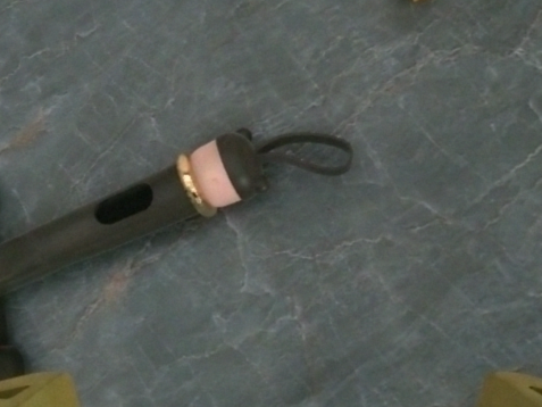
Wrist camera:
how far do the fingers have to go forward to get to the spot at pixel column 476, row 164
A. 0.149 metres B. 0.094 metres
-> B
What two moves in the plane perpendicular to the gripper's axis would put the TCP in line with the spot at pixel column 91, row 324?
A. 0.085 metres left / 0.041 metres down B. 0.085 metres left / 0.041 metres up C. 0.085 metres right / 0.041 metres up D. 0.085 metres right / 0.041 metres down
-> A
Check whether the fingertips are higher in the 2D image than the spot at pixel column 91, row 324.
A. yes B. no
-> B
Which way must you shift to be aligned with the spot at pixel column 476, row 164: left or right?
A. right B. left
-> A
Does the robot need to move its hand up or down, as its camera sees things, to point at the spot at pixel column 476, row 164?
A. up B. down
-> A
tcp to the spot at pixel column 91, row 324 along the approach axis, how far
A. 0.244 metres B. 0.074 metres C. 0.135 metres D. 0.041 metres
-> B
